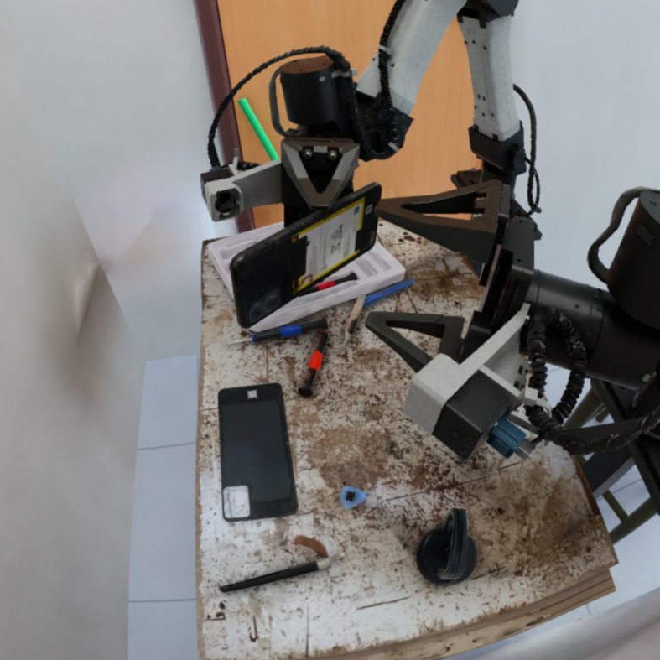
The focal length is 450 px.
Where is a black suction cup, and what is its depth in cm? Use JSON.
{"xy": [444, 544], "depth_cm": 32.9}
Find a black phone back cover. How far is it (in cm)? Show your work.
Pixel: (255, 435)
Edges: (219, 456), (290, 448)
Span in the image = √((290 − 219)² + (456 − 448)²) = 71 px
True span ≈ 7.2 cm
Distance = focal length × true span / span in the image = 450 × 7.2 / 71 = 45.6 cm
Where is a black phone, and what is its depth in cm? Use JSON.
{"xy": [353, 223], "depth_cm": 36.6}
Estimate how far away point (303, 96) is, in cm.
41.3
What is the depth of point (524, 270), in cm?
21.4
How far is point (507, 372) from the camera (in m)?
0.221
